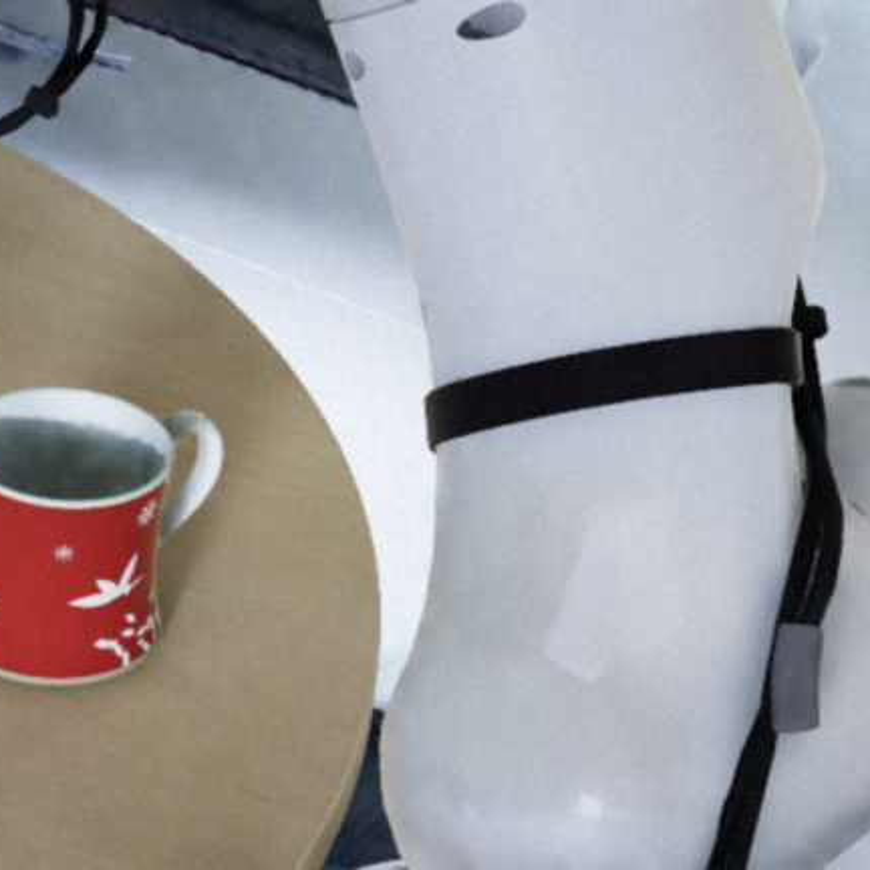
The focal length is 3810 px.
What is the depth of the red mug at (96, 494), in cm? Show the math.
Actual span ≈ 12.6 cm
Edge pixels: (96, 393), (96, 682)
Apparent span = 682 − 393 = 289 px
Distance = focal length × actual span / apparent span = 3810 × 12.6 / 289 = 166.1 cm
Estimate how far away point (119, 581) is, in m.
1.61
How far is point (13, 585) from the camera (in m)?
1.60
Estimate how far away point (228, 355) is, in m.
1.87
